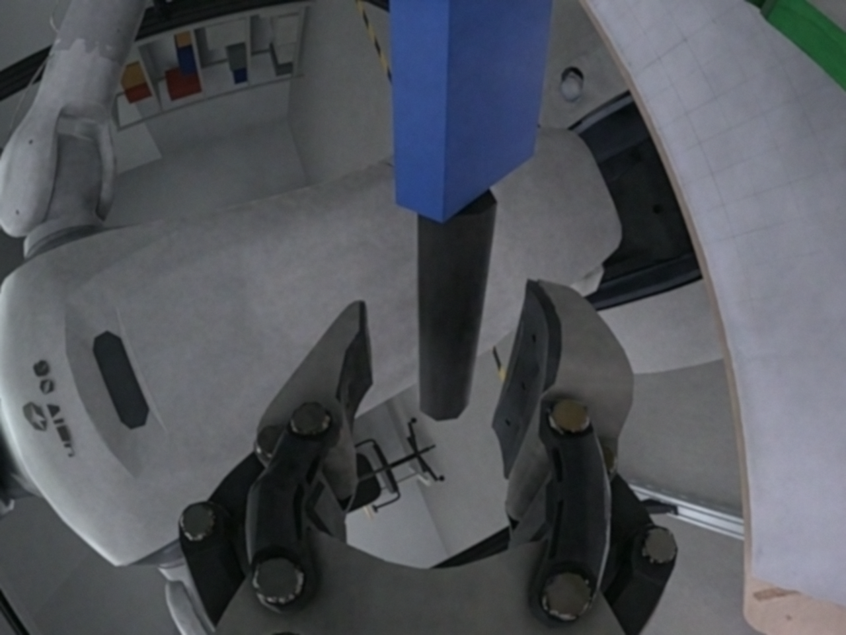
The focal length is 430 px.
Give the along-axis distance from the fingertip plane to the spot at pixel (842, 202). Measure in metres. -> That'd be 0.054 metres.
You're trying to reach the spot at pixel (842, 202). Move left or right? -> I'm going with right.
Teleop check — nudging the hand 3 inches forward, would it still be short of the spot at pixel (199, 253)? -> Yes
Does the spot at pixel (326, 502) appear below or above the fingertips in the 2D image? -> The spot at pixel (326, 502) appears below the fingertips in the 2D image.
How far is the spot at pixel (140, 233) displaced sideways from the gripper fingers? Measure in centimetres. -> 22.9 centimetres to the left, approximately.
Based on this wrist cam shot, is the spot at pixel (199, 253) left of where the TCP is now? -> Yes
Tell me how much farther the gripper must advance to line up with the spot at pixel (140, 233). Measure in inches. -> I'd say 5.3 inches.
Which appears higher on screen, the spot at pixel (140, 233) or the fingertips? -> The spot at pixel (140, 233) is higher in the photo.
